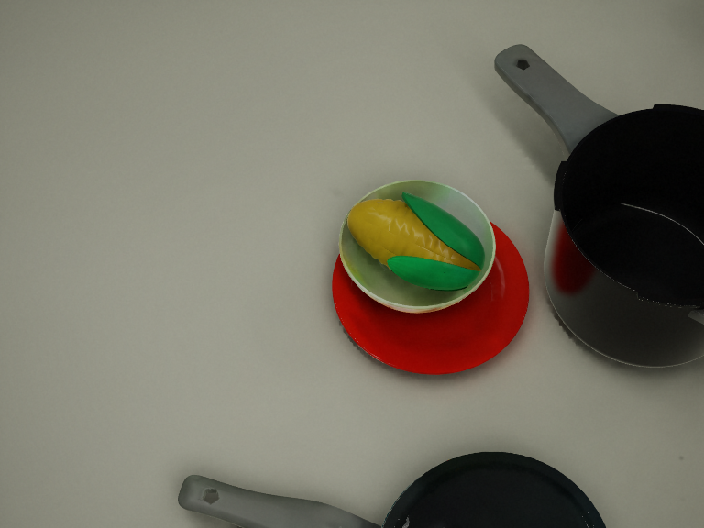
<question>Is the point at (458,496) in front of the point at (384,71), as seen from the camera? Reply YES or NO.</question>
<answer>YES.</answer>
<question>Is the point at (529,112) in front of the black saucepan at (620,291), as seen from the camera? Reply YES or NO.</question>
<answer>NO.</answer>
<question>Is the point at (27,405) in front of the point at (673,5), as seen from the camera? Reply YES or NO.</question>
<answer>YES.</answer>
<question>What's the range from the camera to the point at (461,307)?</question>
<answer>66.6 centimeters.</answer>
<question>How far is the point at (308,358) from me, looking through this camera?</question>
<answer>65.4 centimeters.</answer>
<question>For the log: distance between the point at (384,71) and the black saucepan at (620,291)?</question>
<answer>22.8 centimeters.</answer>
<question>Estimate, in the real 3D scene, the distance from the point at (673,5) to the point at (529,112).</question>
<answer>12.3 centimeters.</answer>
